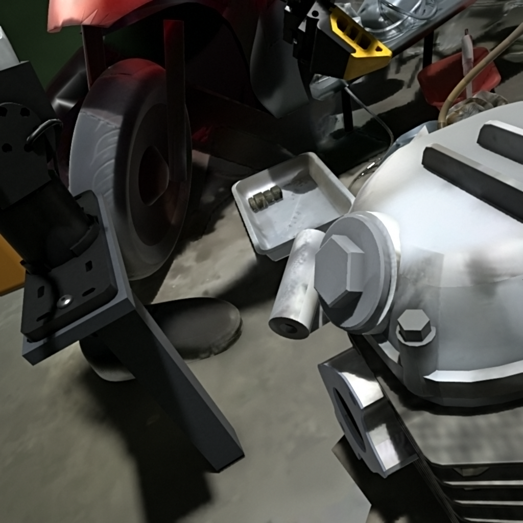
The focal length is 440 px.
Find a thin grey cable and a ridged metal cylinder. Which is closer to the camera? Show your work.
Thin grey cable: pixel (348, 91), depth ≈ 86.3 cm
Ridged metal cylinder: pixel (269, 195), depth ≈ 102.9 cm
Compare the depths: 86.3 < 102.9
Closer: thin grey cable
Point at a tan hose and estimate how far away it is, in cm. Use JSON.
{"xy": [455, 92], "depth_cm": 62.5}
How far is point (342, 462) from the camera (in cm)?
22.5
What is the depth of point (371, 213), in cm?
14.8
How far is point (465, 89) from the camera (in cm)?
114.5
